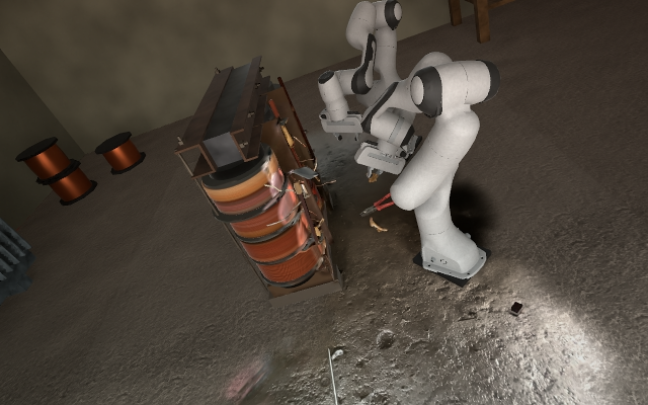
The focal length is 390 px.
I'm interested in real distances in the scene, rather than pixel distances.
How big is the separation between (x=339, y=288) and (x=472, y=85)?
2.710 feet

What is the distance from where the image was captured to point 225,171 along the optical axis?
1058mm

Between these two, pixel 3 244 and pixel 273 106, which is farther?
pixel 3 244

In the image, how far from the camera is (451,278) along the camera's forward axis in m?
1.282

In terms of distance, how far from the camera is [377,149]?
142.5 centimetres

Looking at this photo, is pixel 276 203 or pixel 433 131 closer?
pixel 433 131

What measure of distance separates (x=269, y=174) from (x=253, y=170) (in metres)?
0.051

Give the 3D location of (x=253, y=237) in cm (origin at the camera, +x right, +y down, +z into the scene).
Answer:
(-21.3, 10.6, 117.4)

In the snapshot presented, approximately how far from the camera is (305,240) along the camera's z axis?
1.258 metres

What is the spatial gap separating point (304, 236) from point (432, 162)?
18.35 inches

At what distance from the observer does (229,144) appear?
41.13 inches

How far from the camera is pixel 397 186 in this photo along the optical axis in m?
1.139

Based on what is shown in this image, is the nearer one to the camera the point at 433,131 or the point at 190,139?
the point at 433,131

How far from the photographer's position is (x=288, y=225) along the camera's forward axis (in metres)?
1.186

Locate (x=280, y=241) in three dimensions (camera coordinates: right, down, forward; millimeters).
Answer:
(-132, 120, 1192)

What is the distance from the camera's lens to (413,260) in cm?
140.0

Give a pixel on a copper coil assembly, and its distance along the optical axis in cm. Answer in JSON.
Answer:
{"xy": [251, 169], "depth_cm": 107.3}

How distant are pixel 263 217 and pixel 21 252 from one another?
162.7 centimetres
